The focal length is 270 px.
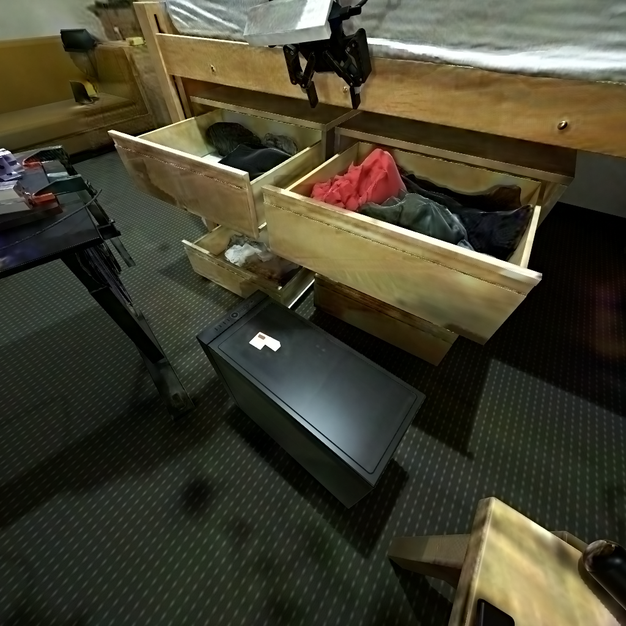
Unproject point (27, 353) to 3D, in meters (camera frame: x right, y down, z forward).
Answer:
(-1.277, 0.182, 1.215)

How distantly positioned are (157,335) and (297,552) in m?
1.031

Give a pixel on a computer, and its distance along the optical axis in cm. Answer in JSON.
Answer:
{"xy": [351, 445], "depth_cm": 54.5}

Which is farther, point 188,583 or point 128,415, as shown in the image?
point 128,415

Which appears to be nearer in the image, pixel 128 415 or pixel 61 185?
pixel 61 185

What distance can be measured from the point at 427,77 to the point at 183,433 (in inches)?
50.61

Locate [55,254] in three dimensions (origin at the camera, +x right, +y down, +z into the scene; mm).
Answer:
(-468, -106, 495)

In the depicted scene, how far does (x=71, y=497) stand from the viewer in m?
0.873

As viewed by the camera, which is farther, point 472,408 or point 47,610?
point 472,408

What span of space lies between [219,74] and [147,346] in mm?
1001

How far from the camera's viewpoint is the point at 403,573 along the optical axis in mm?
761

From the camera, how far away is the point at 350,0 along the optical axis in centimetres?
60.7

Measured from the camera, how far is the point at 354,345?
124.5cm

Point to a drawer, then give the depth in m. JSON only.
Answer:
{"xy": [385, 263], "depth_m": 0.613}

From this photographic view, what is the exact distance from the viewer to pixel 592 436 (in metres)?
0.994

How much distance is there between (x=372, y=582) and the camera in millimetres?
750

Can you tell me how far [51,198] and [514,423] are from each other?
1532 mm

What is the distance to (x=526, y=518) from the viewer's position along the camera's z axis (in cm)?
24.4

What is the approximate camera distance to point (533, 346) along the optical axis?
124.4 centimetres
